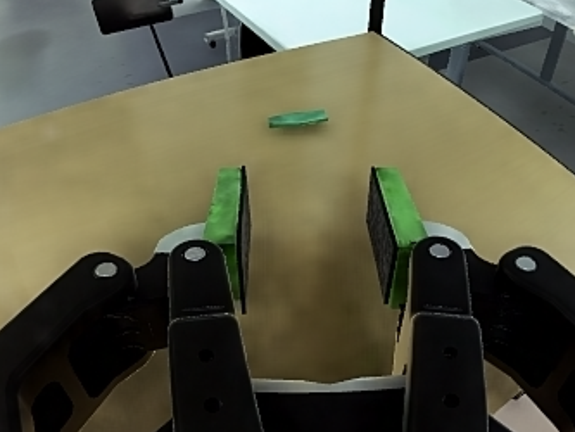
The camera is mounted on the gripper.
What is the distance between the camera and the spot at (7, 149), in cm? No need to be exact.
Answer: 17
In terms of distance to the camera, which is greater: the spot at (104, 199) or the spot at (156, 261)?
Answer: spot at (104, 199)
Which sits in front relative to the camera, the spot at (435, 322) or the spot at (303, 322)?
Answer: spot at (435, 322)
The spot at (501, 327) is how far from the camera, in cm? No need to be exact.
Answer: 9
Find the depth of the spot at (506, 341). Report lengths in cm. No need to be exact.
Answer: 9
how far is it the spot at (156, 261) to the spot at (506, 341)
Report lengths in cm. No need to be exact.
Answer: 8
